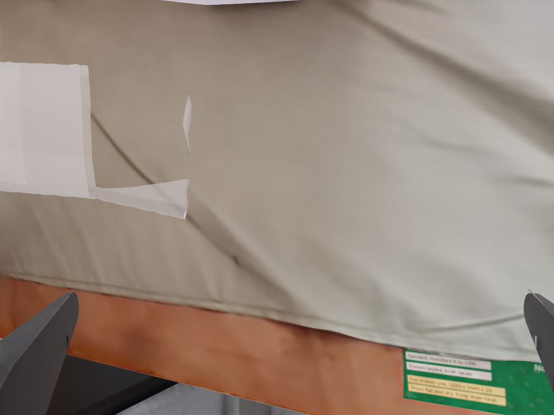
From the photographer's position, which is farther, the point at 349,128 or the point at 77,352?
the point at 77,352

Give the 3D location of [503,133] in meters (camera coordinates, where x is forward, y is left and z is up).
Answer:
(0.314, -0.116, 0.038)

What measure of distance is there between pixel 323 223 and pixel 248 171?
0.062 metres

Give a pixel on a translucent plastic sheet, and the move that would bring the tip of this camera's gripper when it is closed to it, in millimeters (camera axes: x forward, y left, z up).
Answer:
(35, 104), offset (314, 189, 96)

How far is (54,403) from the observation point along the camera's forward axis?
1.782 ft

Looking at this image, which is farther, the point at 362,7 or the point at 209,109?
the point at 209,109

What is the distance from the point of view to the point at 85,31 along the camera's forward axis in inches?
17.59

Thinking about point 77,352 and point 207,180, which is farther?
point 77,352

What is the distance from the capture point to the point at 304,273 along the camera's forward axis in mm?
393

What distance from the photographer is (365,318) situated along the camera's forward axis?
376mm

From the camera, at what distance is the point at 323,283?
0.387 metres

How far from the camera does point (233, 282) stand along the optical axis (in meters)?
0.424

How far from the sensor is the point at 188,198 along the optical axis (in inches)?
16.91

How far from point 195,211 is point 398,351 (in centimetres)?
16.6

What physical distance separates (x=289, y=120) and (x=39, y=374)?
0.276 metres

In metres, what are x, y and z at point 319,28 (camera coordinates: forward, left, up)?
(0.353, -0.024, 0.103)

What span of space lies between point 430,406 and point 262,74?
226 mm

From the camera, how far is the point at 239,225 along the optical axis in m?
0.411
